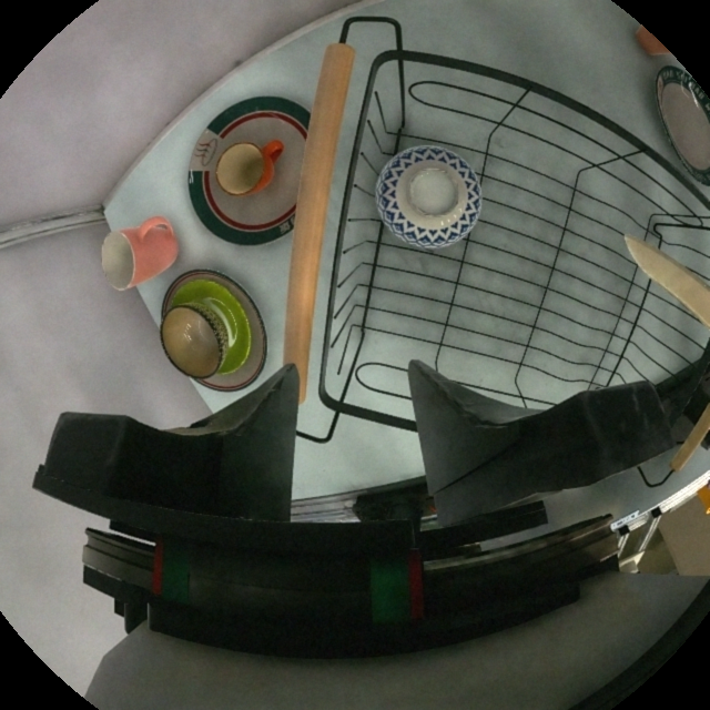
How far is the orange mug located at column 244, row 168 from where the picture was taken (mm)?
approx. 310 millimetres
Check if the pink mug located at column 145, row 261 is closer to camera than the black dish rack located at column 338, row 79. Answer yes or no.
no
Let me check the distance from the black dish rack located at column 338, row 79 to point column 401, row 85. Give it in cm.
approx. 11.7 centimetres
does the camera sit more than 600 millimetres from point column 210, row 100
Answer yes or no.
no
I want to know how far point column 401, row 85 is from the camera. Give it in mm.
approx. 188 millimetres
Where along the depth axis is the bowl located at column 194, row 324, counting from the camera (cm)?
approx. 41.5 centimetres
